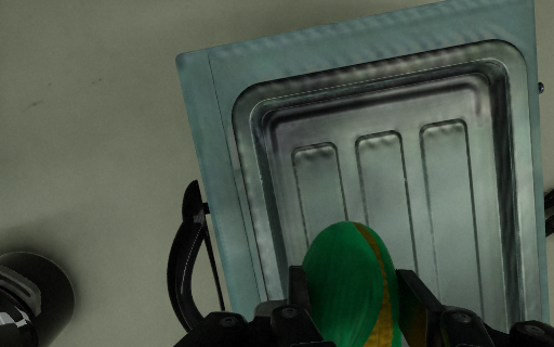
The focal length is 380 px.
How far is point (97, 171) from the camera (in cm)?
41.0
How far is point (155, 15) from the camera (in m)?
0.381
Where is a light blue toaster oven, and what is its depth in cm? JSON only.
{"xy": [211, 105], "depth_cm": 19.8}
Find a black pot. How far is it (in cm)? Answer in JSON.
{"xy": [26, 283], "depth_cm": 34.7}
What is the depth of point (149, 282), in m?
0.433
